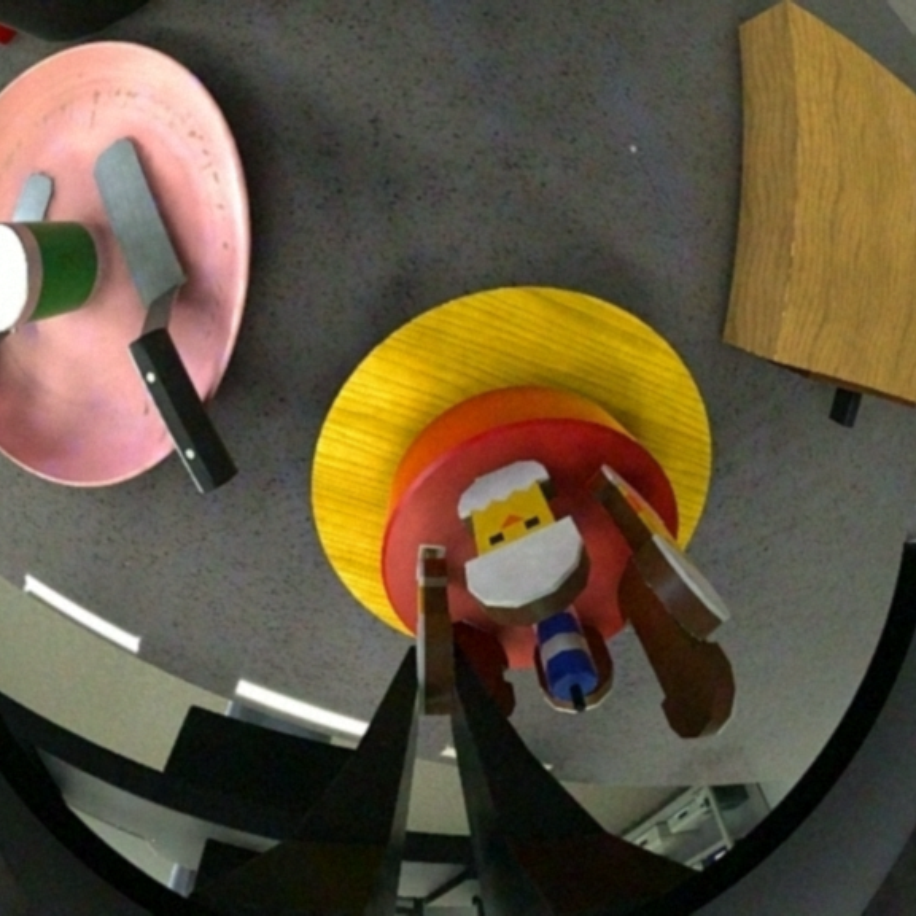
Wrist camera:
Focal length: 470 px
In the gripper frame, the vertical correction needed to align with the utensil at <129, 228> is 4.6 in up.
In the gripper frame, the vertical correction needed to align with the tin at <29, 253> is 4.4 in up.
The fingertips would come level with the tin at <29, 253> after a forward move of 2.9 in.
Compared with the jaws, the tin at <29, 253> is off to the left.
